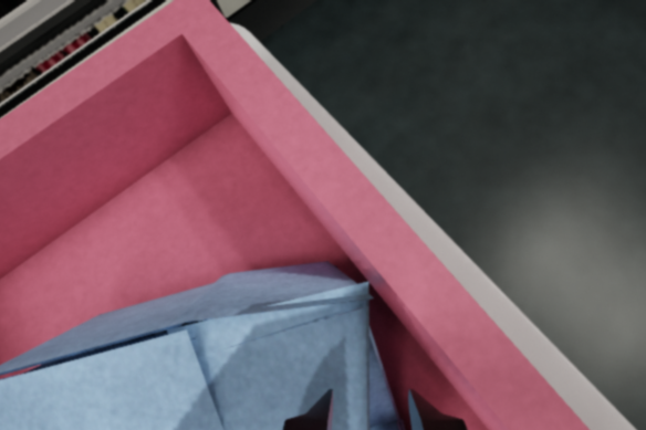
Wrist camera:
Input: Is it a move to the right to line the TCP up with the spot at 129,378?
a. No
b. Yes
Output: a. No
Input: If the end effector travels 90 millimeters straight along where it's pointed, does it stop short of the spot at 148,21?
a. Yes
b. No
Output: a. Yes
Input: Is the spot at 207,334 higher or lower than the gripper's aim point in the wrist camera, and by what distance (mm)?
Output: Up: 15 millimeters.
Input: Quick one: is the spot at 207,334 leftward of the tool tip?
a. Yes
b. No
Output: a. Yes
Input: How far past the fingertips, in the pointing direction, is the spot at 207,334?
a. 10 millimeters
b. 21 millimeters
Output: b. 21 millimeters
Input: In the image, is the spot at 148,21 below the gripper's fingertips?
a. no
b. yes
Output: a. no
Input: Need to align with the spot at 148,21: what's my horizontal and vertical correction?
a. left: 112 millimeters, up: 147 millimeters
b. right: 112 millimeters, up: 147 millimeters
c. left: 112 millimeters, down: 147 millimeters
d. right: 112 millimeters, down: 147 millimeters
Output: a. left: 112 millimeters, up: 147 millimeters
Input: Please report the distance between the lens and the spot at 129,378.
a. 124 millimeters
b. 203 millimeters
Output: b. 203 millimeters
